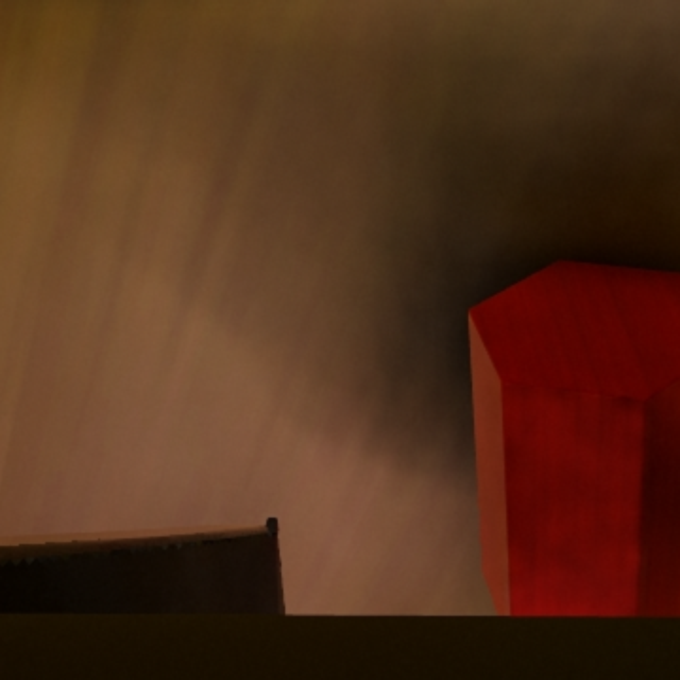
[INFO] fingertip aim correction toward the spot at pixel [233, 204] (cm): left: 2.6, up: 3.0
[INFO] the spot at pixel [165, 180] relative to gripper (cm): left: 3.2, up: 3.2, forward: 1.6
